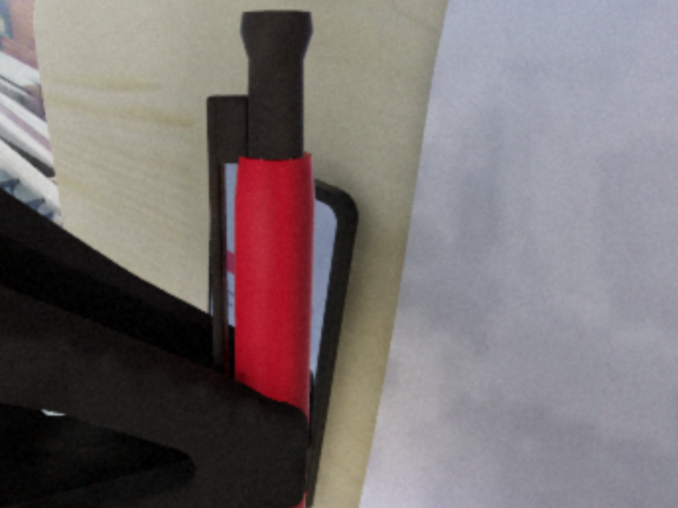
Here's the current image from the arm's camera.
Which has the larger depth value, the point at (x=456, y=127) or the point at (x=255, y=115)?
the point at (x=456, y=127)
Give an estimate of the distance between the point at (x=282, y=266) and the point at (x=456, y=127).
10.8 cm
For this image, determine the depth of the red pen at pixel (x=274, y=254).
7.2 cm
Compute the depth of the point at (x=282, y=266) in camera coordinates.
7.3 cm
